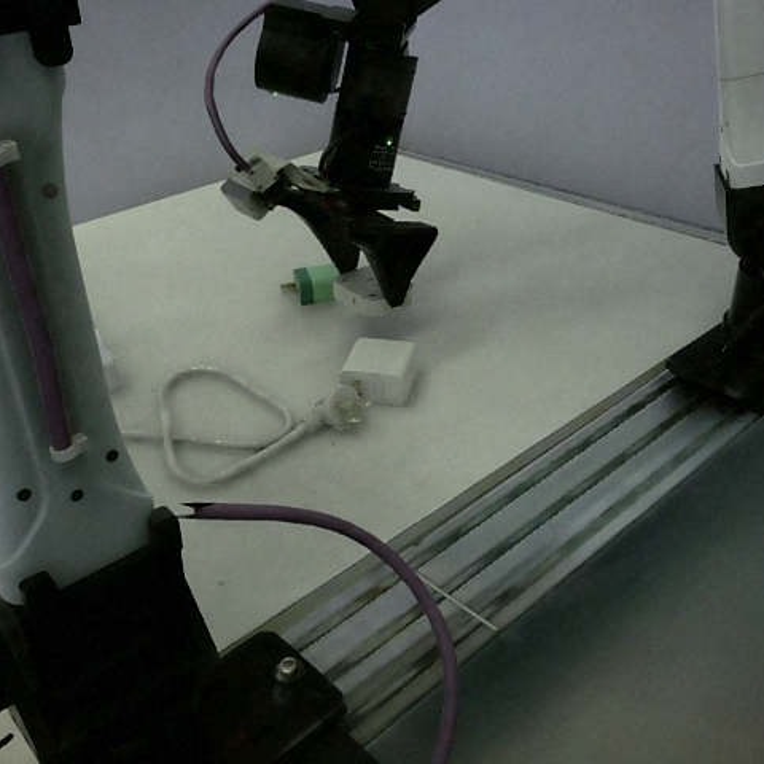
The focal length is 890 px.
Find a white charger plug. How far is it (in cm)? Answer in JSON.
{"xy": [384, 360], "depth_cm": 73.4}
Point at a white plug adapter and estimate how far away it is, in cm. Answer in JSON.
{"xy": [360, 280], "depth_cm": 81.1}
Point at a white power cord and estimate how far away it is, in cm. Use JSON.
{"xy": [339, 401], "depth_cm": 69.1}
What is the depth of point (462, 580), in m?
0.567
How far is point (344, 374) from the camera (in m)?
0.726
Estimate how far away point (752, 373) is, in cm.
70.3
